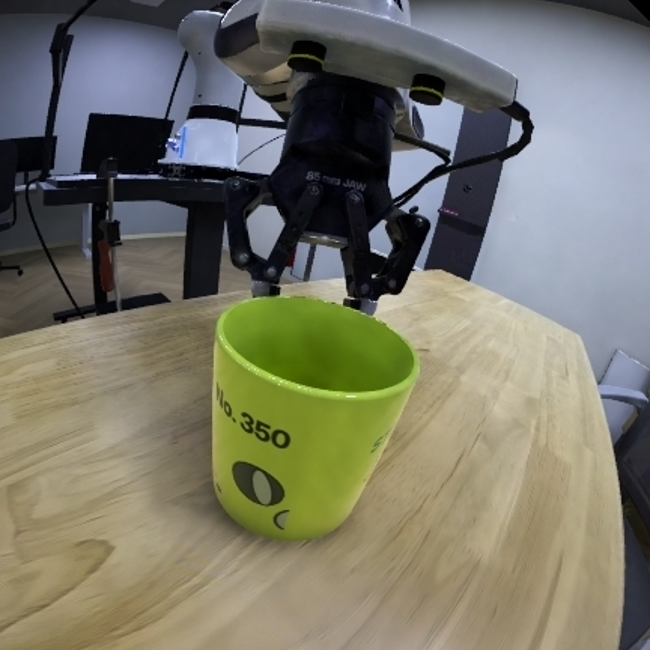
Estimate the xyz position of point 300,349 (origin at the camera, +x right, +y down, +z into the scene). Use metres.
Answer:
(-0.014, 0.014, 0.178)

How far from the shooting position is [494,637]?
0.290 ft

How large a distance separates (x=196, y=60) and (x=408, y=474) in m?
0.821

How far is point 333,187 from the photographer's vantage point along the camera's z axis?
0.639 feet

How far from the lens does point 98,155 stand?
87.4cm

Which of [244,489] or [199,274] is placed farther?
[199,274]

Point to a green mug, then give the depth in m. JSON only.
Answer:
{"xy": [291, 355], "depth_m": 0.179}

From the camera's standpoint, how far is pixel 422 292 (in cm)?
65.4

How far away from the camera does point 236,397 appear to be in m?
0.105

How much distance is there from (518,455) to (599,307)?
177.1 cm

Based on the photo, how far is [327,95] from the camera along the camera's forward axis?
166 mm

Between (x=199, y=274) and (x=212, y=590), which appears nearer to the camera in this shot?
(x=212, y=590)

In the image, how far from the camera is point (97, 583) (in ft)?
0.264

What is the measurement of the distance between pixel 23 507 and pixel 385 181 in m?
0.290

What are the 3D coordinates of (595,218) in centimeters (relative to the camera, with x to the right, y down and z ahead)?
(148.0, -60.0, 127.4)

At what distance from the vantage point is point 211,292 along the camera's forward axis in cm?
70.1

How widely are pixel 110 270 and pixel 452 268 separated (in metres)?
1.864

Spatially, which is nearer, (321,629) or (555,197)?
(321,629)
